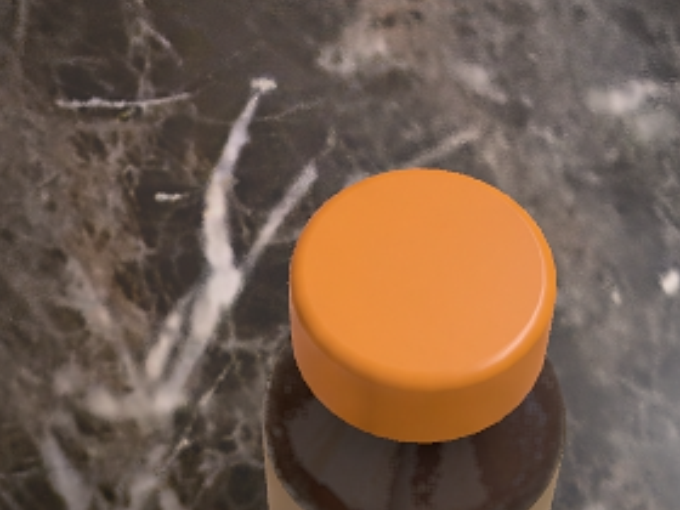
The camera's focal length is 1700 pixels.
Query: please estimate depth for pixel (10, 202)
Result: 0.339 metres
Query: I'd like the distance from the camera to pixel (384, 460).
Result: 0.218 metres
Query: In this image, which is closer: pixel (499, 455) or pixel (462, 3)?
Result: pixel (499, 455)
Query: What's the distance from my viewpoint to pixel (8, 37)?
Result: 0.364 metres
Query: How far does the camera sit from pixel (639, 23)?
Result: 0.366 metres
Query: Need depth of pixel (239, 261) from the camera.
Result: 0.330 metres
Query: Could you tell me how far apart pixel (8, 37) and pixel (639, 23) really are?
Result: 0.135 metres
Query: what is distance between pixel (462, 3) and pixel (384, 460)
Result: 0.172 metres
